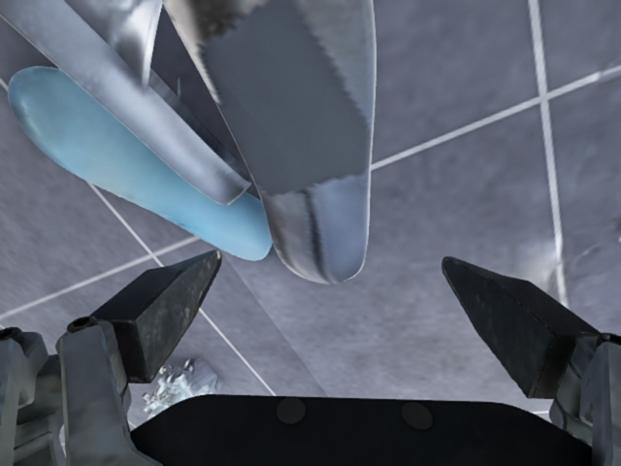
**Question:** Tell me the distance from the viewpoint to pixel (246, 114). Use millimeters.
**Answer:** 166

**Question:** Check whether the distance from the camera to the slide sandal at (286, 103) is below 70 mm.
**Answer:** No.

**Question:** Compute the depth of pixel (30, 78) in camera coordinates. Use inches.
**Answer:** 9.5

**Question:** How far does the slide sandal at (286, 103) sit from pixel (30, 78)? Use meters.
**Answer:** 0.248

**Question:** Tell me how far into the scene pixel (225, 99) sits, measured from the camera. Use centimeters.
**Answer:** 16.2

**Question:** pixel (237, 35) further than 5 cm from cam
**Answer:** Yes.

